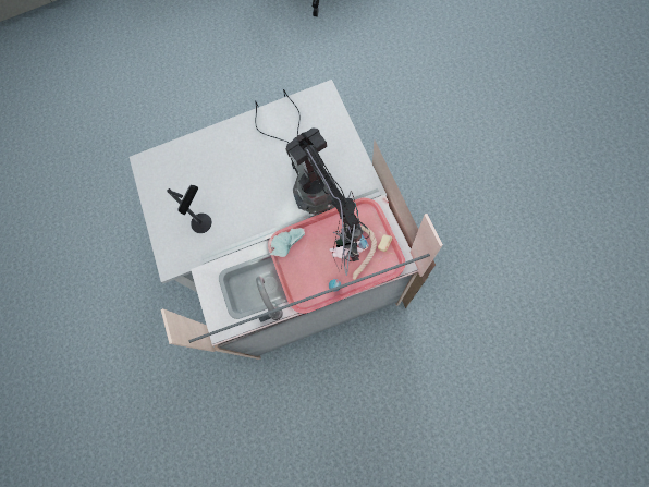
### I need to know: is the spot at pixel (563, 384) over 20 ft from the camera? (Y/N)
N

### More than 2.5 ft between the camera and the teal cloth near (285, 244)? (Y/N)
Y

### What distance is there between the teal cloth near (285, 244) and the spot at pixel (181, 125)? Use feet. Leave out the unit.
4.7

### From this vantage point, how far off is the spot at pixel (574, 471)? Use feet. Leave out the unit.
6.6

